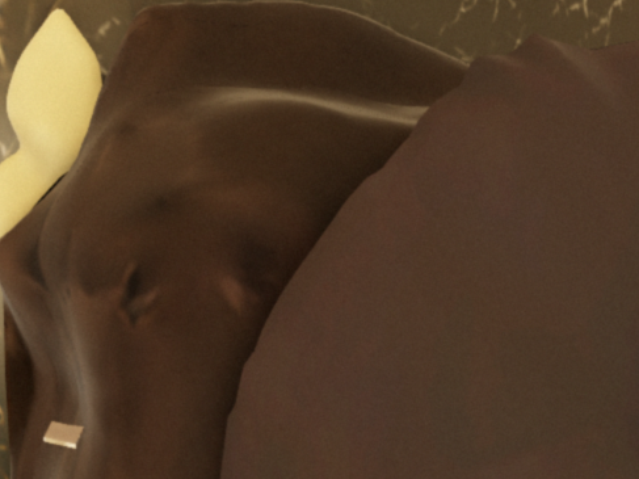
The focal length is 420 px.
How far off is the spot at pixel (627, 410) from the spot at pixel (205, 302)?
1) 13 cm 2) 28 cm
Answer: 1) 13 cm
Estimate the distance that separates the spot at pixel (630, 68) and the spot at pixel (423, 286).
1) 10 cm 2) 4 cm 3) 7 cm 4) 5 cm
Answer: 1) 10 cm
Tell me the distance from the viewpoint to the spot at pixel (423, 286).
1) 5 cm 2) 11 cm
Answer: 2) 11 cm
